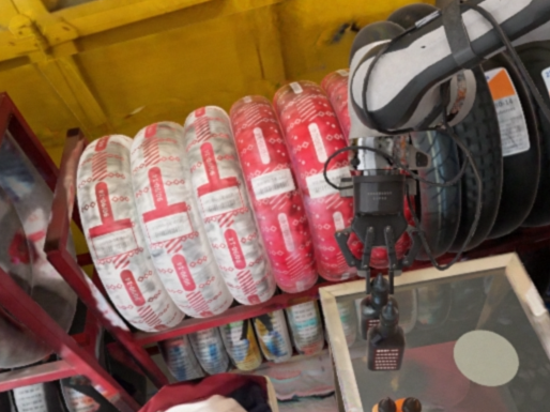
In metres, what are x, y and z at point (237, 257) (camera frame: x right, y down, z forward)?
(-0.082, 0.111, 1.048)

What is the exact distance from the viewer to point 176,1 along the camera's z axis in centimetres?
125.4

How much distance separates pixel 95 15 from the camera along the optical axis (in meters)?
1.27

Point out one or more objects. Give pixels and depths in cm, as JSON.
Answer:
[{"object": "white wrapped tire", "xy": [168, 172], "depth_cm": 105.1}, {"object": "red tire rack", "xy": [65, 200], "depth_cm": 108.5}]

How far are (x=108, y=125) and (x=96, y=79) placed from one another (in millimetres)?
134

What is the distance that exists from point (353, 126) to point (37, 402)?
1.17 meters

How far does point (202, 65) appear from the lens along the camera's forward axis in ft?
4.74

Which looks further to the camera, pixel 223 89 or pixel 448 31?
pixel 223 89

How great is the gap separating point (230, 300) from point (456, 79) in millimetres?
775

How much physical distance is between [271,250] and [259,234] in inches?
1.71

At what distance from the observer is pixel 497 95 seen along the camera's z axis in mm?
1047

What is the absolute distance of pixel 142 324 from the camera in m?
1.13

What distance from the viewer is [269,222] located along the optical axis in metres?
1.04

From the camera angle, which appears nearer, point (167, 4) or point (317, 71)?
point (167, 4)

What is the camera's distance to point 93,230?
1023 millimetres

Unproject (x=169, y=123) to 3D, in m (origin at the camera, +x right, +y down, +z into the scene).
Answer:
(-0.253, -0.195, 1.194)

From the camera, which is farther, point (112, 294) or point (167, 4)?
point (167, 4)

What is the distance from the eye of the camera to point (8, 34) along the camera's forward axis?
1.26 metres
